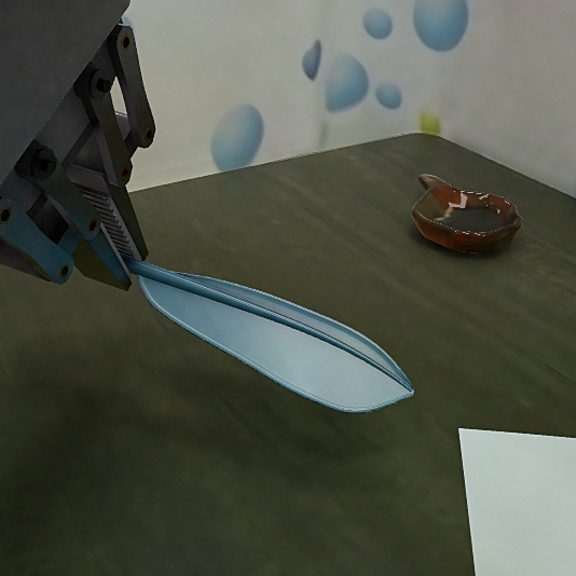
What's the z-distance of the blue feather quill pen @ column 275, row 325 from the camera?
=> 0.283 metres.
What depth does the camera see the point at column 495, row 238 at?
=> 0.435 metres.
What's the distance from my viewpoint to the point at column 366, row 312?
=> 0.388 metres.
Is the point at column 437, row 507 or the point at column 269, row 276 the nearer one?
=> The point at column 437, row 507.
